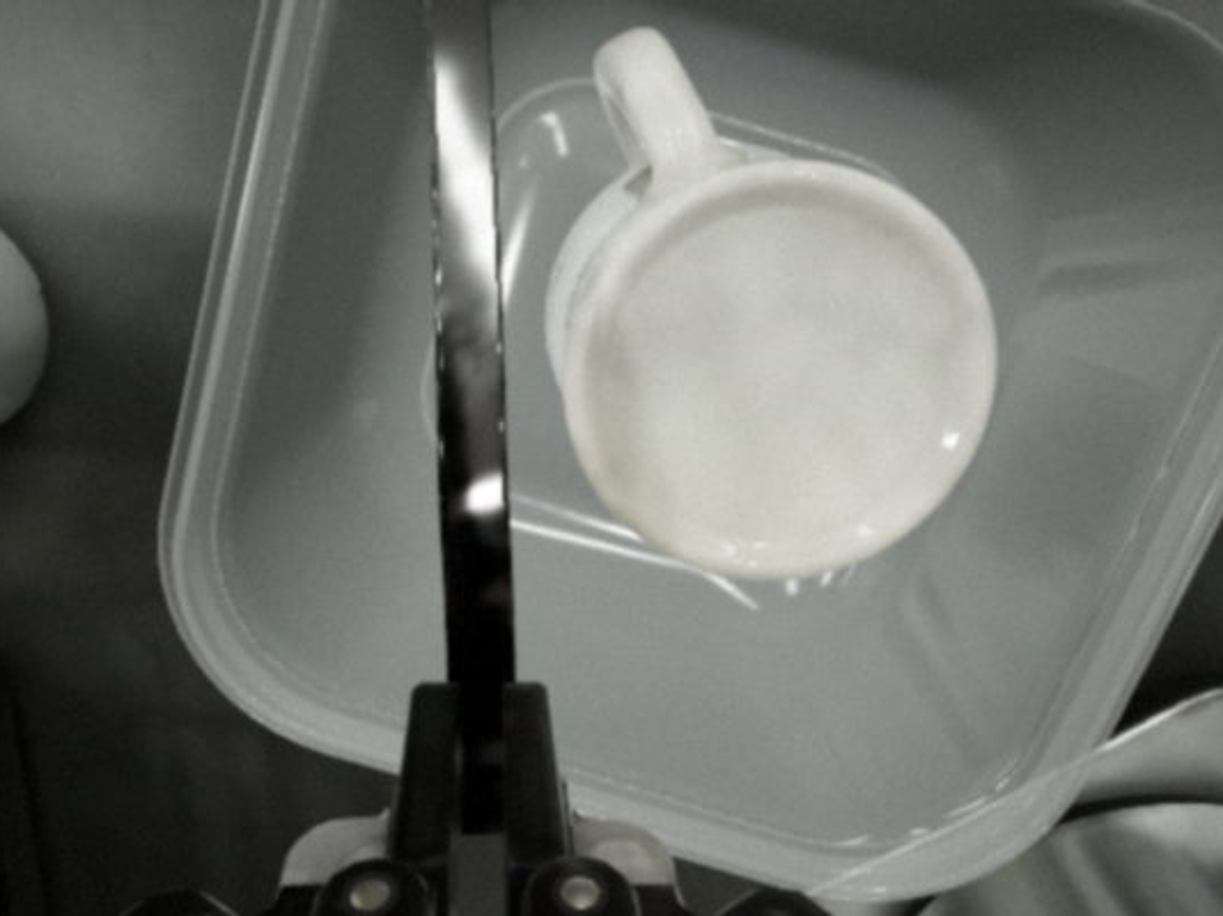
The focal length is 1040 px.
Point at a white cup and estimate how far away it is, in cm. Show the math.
Pixel: (760, 308)
Edge pixels: (616, 516), (843, 165)
Span in the image = sqrt((843 - 616)^2 + (516 - 165)^2) = 418 px
Physical span ≈ 6.9 cm
Depth = focal length * physical span / span in the image = 1040 * 6.9 / 418 = 17.2 cm
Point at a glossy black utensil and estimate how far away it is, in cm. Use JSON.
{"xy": [485, 545], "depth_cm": 14.6}
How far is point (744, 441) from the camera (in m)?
0.181
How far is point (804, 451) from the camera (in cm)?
18.1
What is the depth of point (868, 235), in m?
0.171
